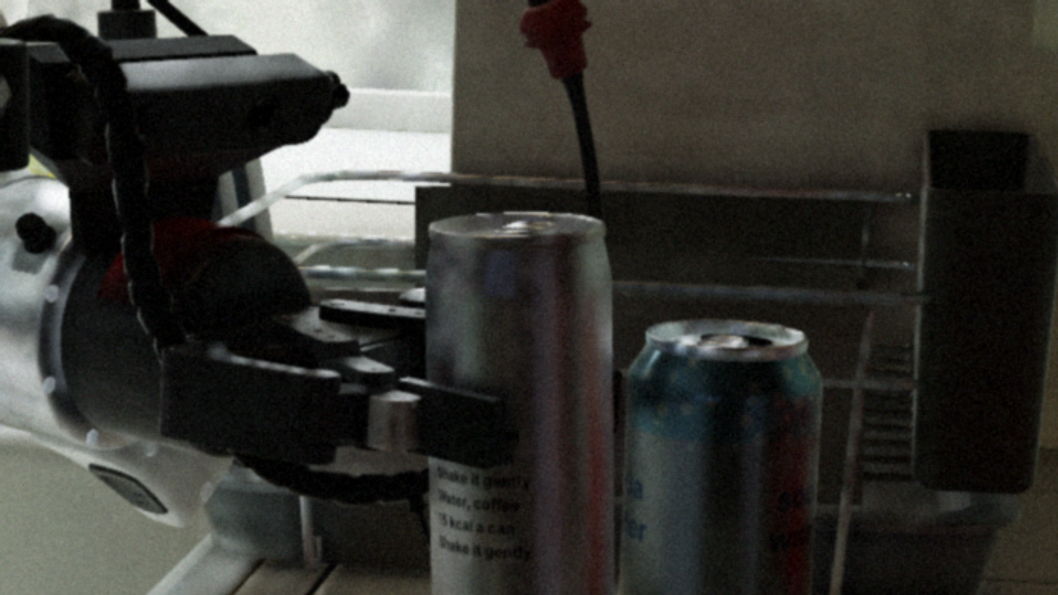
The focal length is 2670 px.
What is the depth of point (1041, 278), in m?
0.98
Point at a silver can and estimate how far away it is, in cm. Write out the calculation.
Location: (536, 510)
Edge pixels: (429, 475), (613, 473)
Apparent size = sqrt((613 - 429)**2 + (475 - 473)**2) = 184 px
True size ~ 5.7 cm
Depth = focal length * true size / apparent size = 2670 * 5.7 / 184 = 82.7 cm
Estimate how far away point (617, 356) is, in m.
1.00
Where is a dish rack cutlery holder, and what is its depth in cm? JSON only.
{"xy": [1005, 238], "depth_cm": 97.7}
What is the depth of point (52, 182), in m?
0.92
